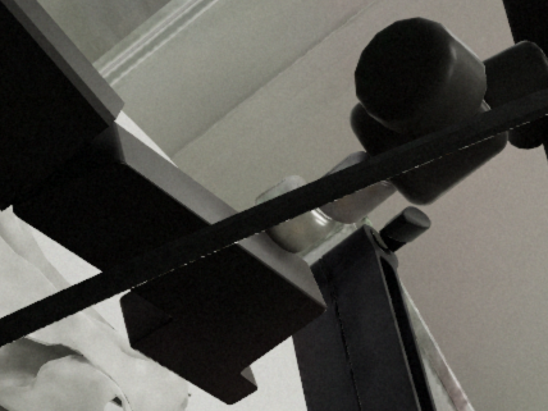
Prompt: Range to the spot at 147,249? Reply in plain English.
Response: About 17.9 in from the camera.

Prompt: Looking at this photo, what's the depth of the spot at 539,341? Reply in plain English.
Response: 98.0 in, roughly.

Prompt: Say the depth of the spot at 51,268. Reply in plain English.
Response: I'd say 45.3 in.

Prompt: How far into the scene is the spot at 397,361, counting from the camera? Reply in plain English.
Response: Close to 35.6 in.

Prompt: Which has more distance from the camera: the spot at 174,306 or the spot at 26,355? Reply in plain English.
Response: Probably the spot at 26,355.

